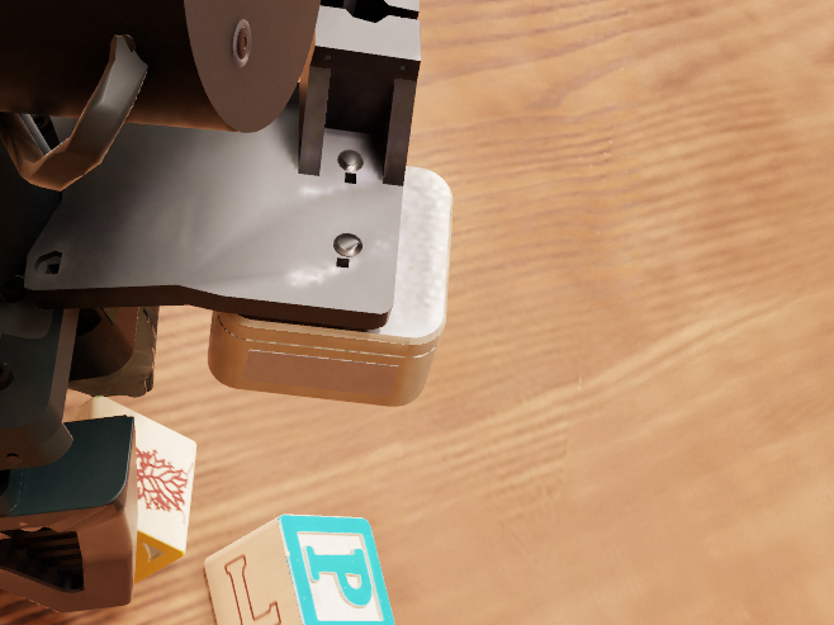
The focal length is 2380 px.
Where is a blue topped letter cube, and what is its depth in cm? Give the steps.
Position in the image: (327, 604)
Edges: (214, 613), (381, 572)
Size in pixels = sqrt((381 - 214)^2 + (613 - 572)^2) = 172 px
Actual size ≈ 4.2 cm
Depth = focal length * actual size / size in pixels = 2380 * 4.2 / 172 = 58.1 cm
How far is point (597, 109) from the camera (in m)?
0.77
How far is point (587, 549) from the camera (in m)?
0.68
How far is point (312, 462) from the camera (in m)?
0.62
